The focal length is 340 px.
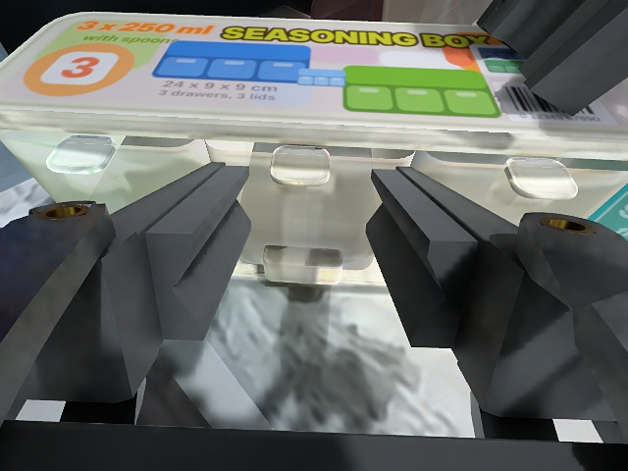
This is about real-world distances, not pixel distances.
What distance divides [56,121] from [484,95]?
14.9cm

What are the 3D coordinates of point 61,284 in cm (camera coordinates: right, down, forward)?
(-2.3, 0.4, 3.0)

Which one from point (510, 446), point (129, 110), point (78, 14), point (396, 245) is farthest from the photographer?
point (78, 14)

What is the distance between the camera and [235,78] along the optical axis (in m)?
0.13

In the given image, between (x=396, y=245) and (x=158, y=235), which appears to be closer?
(x=158, y=235)

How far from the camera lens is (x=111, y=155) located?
0.378 ft

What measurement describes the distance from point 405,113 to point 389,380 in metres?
0.11

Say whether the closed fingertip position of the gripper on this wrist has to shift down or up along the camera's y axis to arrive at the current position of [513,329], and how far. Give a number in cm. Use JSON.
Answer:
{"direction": "down", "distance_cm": 2.4}

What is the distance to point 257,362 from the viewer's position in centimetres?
15.3

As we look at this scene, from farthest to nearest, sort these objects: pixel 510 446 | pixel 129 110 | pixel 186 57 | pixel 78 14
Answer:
pixel 78 14, pixel 186 57, pixel 129 110, pixel 510 446

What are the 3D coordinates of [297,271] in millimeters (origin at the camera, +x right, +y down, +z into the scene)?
(-8, 17, 160)

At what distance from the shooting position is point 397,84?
128 mm

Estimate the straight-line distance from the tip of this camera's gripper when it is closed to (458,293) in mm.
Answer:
61

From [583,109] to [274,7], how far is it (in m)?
0.37

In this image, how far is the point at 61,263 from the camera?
0.101 ft

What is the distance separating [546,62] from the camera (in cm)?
10.7

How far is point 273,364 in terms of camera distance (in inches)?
6.01

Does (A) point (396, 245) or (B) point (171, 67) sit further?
(B) point (171, 67)

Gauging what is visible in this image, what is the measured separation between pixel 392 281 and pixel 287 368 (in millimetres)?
94

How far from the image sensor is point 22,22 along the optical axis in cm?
23.8

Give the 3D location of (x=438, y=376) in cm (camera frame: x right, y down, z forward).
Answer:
(5.4, 6.2, 15.3)

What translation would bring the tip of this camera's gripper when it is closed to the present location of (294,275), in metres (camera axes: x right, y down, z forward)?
(-0.008, 0.030, 0.054)

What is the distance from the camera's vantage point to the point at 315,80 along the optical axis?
0.420ft

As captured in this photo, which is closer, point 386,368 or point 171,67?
point 171,67

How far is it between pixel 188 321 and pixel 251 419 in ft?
0.30

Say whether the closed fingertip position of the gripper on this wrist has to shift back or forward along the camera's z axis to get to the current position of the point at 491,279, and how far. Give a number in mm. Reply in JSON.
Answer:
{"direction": "back", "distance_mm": 59}

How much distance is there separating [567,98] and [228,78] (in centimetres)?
11.5
